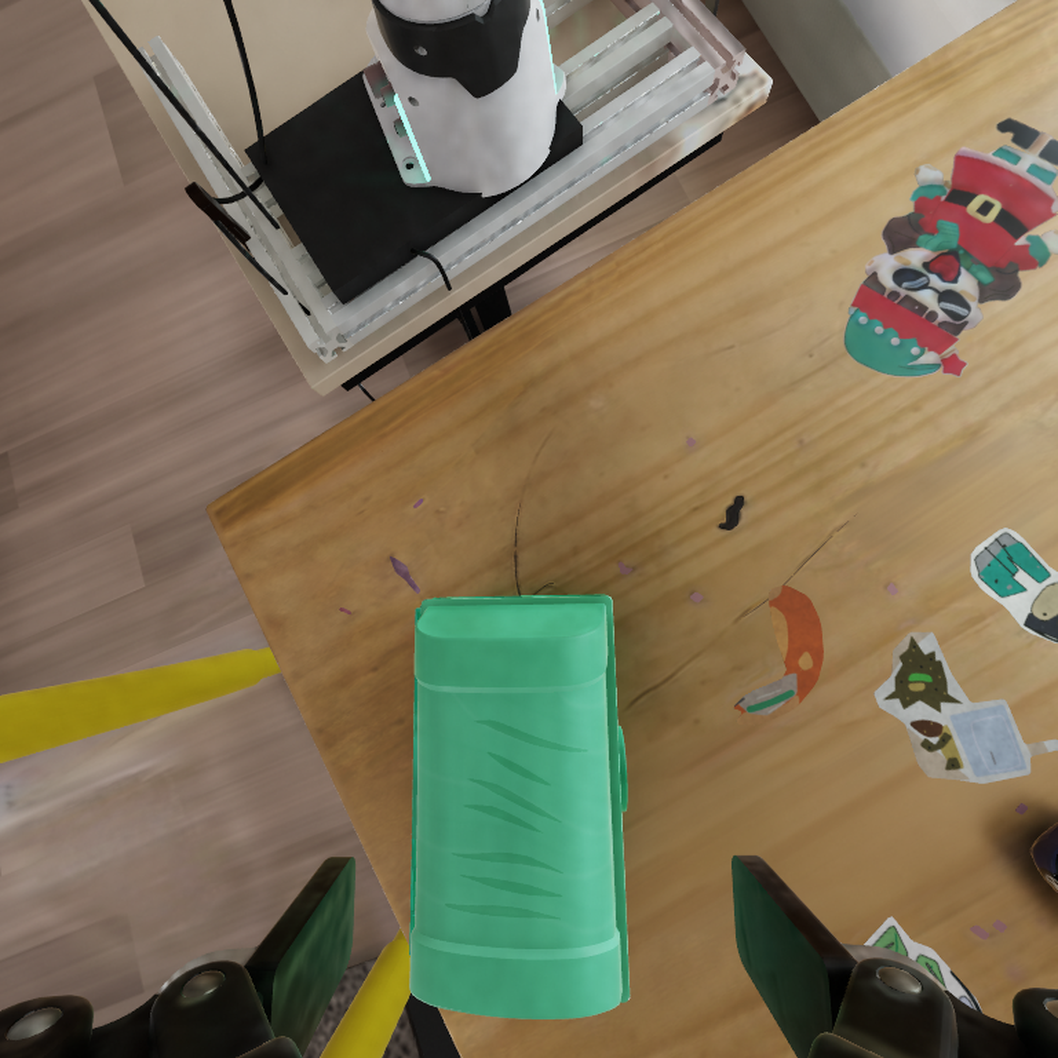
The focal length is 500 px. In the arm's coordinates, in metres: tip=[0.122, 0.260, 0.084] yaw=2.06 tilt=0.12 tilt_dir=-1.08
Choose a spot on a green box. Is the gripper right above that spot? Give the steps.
Green box: pixel (478, 762)
Going straight down, the gripper lands at: (551, 816)
Error right in the picture ≈ -0.024 m
Error up in the picture ≈ 0.016 m
Picture right, in the arm's axes = (cos(yaw), sin(yaw)) = (cos(2.06), sin(2.06)) = (-0.470, 0.883)
Picture up, in the arm's axes = (-sin(yaw), cos(yaw)) = (-0.883, -0.470)
Move = error right × picture right + error up × picture up = -0.024 × (-0.470, 0.883) + 0.016 × (-0.883, -0.470) = (-0.003, -0.029) m
Target = tip + move = (0.122, 0.260) + (-0.003, -0.029) = (0.119, 0.231) m
Distance to move = √((-0.003)² + (-0.029)²) = 0.029 m
Lined up (within 0.02 m)? 0.029 ≥ 0.02, so no
